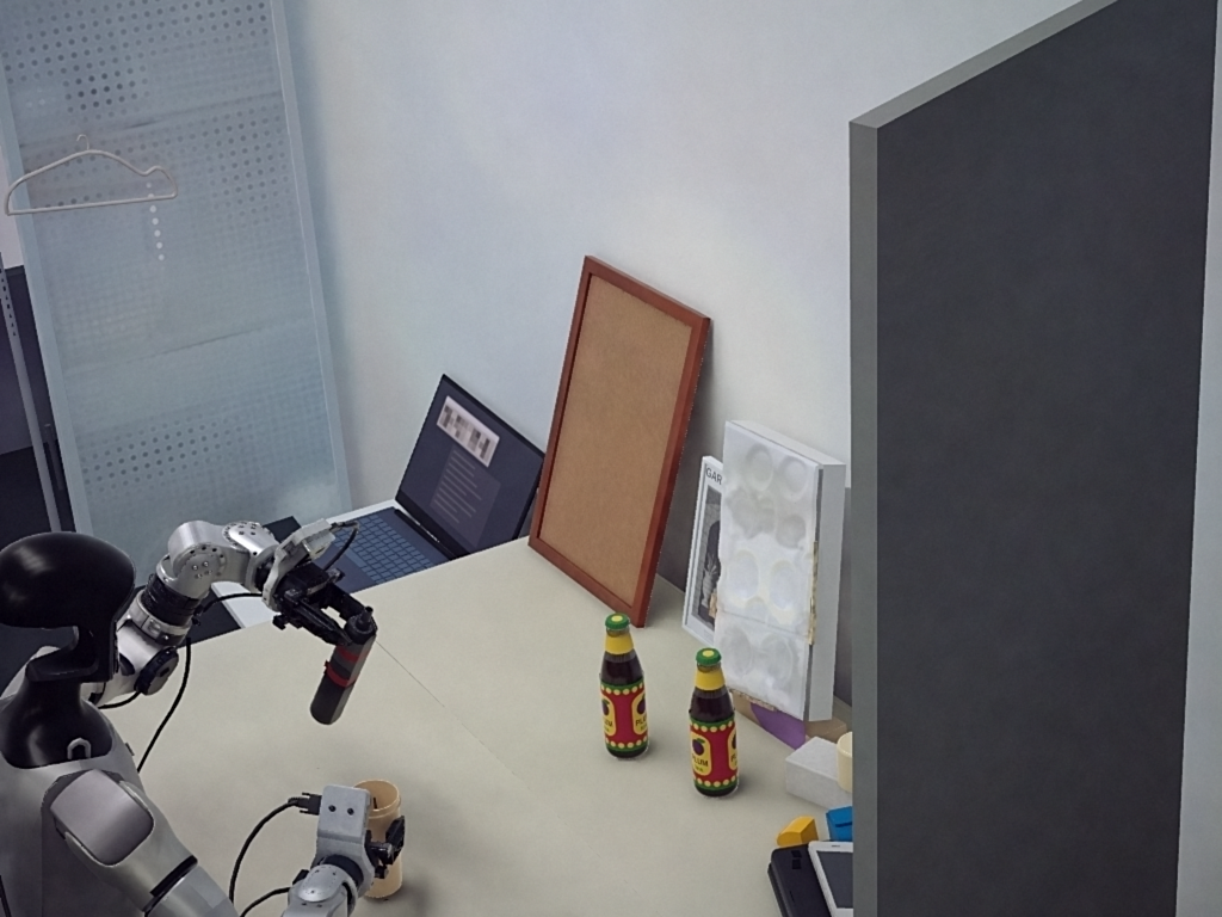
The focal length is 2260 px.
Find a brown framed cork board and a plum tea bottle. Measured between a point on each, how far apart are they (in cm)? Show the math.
Brown framed cork board: at (592, 529), depth: about 302.2 cm
Plum tea bottle: at (708, 708), depth: about 251.8 cm
Gap across the image: about 22.7 cm
Depth gap = 302.2 - 251.8 = 50.4 cm
Straight-line distance = sqrt(gap across the image^2 + depth gap^2) = sqrt(22.7^2 + 50.4^2) = 55.3 cm
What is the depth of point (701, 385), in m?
2.89
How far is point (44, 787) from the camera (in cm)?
209.2
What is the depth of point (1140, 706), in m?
1.99
